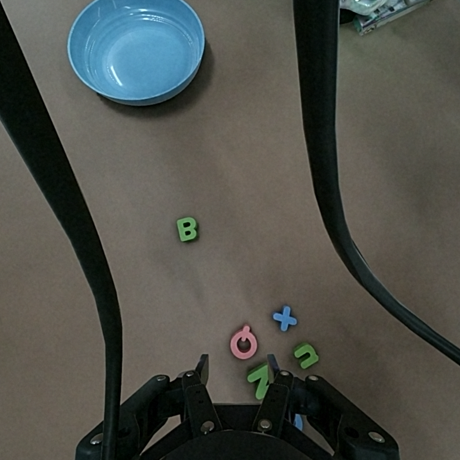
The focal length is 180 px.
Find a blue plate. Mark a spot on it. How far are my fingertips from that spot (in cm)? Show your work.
Where the fingertips would meet: pixel (236, 362), depth ≈ 17.9 cm
Blue plate: pixel (122, 49), depth ≈ 29.2 cm
Ahead = object depth - fingertip depth = 29.2 - 17.9 = 11.3 cm
Right of the fingertips ≈ -18.3 cm
Down from the fingertips ≈ -43.0 cm
Straight-line distance = √(ahead² + right² + down²) = √(11.3² + (-18.3)² + (-43.0)²) = 48.1 cm
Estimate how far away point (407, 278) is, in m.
0.249
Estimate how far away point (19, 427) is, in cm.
22.0
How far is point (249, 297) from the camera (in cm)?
24.4
